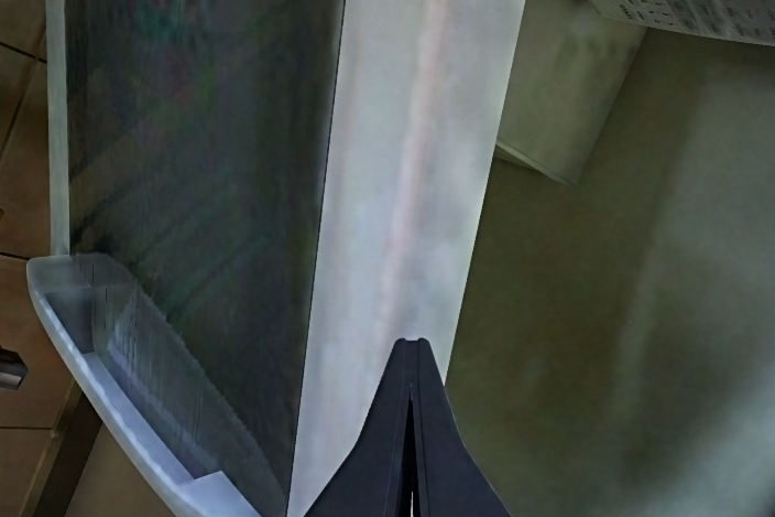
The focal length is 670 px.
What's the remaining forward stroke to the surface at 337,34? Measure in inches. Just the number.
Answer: 2.6
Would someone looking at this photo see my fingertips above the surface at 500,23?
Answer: Nope.
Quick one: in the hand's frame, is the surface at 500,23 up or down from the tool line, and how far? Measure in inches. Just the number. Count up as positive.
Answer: 2.1
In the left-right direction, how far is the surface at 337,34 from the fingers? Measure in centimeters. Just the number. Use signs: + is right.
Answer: -1.9
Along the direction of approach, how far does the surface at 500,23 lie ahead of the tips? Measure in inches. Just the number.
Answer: 2.1
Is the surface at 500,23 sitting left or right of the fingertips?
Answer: right
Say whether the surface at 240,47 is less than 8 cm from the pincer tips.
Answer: Nope.
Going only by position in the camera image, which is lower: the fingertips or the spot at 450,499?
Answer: The spot at 450,499.
